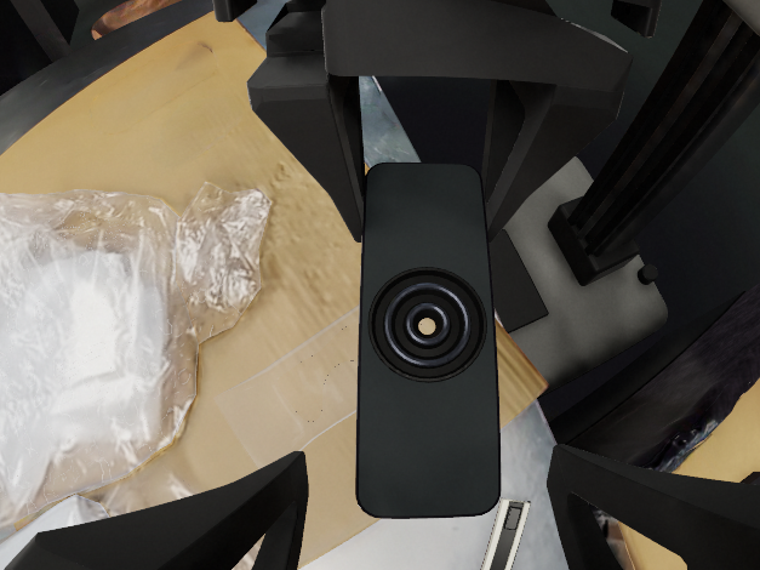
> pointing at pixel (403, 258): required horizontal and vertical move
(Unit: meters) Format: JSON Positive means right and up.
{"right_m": -0.007, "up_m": 0.049}
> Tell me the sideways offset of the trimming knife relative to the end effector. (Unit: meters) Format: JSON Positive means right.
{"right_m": 0.062}
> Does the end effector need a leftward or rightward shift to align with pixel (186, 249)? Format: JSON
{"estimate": "left"}
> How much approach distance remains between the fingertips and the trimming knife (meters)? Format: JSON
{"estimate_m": 0.114}
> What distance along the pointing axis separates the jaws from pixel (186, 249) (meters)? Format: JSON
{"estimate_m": 0.212}
